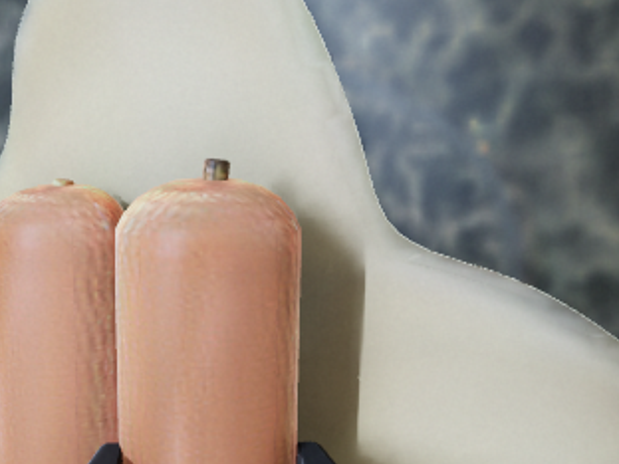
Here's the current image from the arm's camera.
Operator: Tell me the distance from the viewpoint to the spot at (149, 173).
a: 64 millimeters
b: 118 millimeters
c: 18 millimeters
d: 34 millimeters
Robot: b: 118 millimeters
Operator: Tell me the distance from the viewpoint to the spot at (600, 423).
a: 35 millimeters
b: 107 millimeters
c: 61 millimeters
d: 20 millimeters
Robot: b: 107 millimeters
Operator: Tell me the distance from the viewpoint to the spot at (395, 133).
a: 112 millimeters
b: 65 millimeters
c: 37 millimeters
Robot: a: 112 millimeters
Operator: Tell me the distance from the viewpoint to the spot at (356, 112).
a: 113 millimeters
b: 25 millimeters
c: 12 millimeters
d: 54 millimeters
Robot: a: 113 millimeters
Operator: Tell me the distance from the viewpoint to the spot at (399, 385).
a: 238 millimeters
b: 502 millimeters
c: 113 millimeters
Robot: c: 113 millimeters
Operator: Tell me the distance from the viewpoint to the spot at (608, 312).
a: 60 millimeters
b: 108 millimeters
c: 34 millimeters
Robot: b: 108 millimeters
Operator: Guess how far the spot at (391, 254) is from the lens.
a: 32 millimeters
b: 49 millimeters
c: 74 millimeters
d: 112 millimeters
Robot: d: 112 millimeters
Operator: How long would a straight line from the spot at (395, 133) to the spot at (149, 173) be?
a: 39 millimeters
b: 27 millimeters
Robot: a: 39 millimeters
